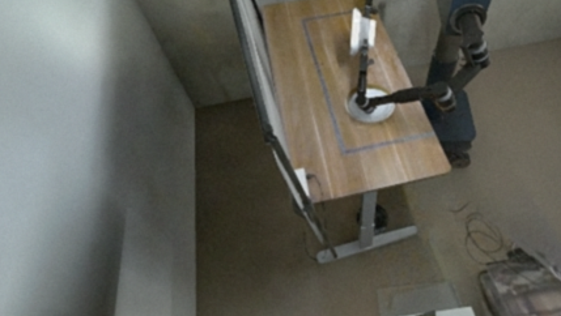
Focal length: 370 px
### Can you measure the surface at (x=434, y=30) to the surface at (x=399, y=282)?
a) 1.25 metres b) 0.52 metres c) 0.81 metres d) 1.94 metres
d) 1.94 metres

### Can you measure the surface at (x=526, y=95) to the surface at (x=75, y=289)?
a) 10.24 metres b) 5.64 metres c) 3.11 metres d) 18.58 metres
c) 3.11 metres

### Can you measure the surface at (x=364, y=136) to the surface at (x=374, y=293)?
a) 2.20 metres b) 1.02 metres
b) 1.02 metres

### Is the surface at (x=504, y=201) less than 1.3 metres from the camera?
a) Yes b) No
b) No

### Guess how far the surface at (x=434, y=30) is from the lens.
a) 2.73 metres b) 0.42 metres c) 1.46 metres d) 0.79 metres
a) 2.73 metres

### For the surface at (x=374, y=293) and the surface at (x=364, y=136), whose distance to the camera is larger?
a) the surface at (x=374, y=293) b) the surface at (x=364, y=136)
a) the surface at (x=374, y=293)

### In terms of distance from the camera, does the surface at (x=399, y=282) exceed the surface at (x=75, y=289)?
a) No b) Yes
b) Yes

